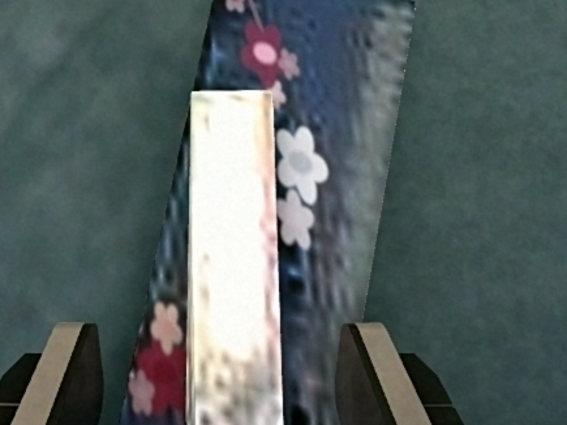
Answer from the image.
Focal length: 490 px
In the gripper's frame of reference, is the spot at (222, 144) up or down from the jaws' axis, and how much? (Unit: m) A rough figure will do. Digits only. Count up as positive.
0.03
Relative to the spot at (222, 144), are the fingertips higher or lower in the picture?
lower
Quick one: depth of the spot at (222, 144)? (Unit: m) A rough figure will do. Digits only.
0.12
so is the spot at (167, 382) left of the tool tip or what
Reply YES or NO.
YES
